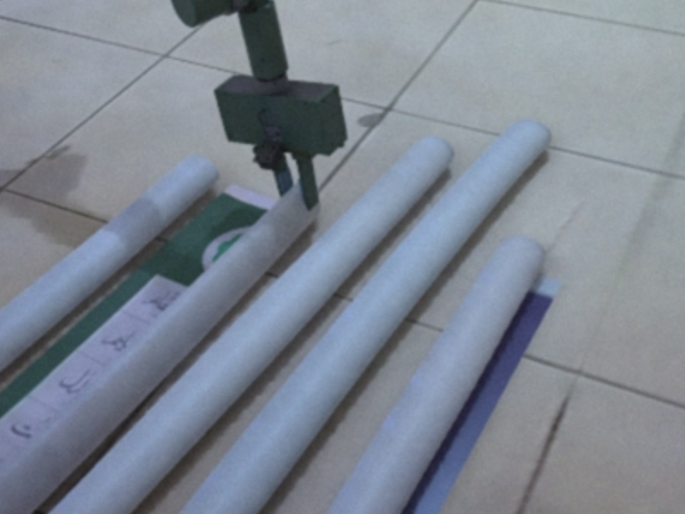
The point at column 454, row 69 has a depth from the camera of 1.52 m.
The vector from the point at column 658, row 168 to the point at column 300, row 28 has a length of 0.66 m.
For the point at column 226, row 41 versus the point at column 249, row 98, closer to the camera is the point at column 249, row 98.
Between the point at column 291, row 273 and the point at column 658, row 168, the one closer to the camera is the point at column 291, row 273.
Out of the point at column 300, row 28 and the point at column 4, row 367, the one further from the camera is the point at column 300, row 28.
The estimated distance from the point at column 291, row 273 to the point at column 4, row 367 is 0.34 m.
